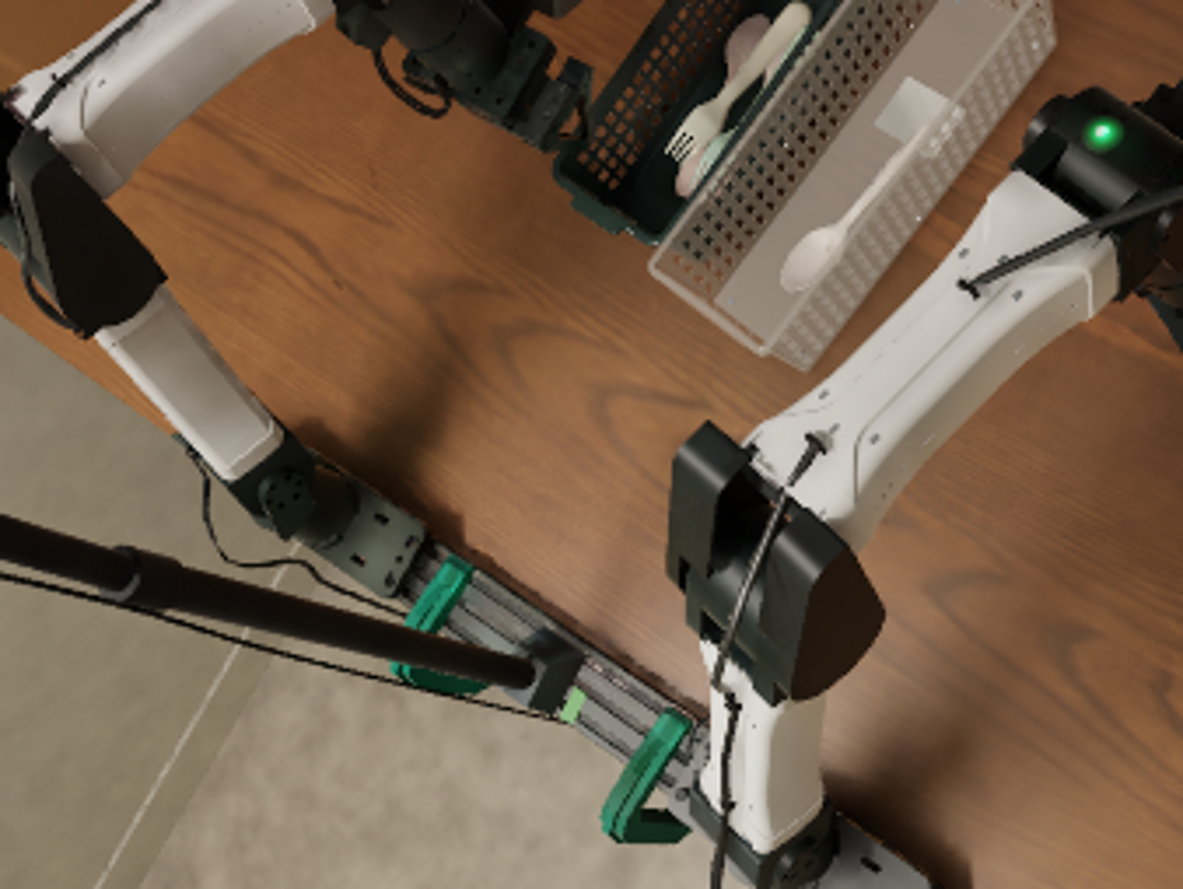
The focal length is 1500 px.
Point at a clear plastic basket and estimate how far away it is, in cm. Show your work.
Position in the image: (960, 92)
Edge pixels: (789, 73), (946, 192)
Span in pixels = √((946 - 789)² + (192 - 73)²) = 197 px
True span ≈ 14.7 cm
Depth = focal length × true span / span in pixels = 1500 × 14.7 / 197 = 111.9 cm
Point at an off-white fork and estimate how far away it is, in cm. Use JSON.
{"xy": [705, 117], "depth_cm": 119.7}
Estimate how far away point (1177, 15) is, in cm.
109.7
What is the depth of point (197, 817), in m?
2.211
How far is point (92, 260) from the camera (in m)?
0.875
